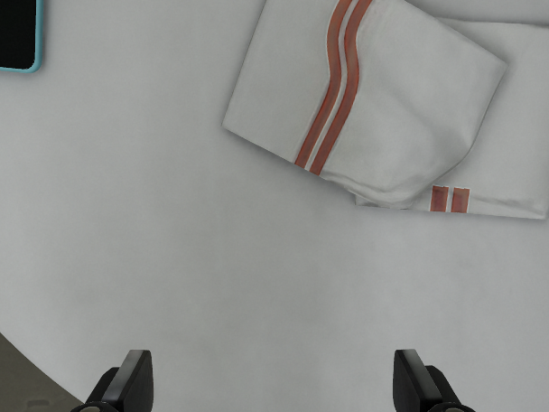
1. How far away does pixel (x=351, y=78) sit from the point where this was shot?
0.425 m.
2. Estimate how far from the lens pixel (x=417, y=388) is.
0.170 m.
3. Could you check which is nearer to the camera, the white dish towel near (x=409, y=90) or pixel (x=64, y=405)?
The white dish towel near (x=409, y=90).
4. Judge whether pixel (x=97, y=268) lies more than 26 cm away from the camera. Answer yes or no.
Yes.
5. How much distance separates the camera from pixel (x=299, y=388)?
0.486 m.
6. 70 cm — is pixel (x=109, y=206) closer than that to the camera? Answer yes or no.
Yes.
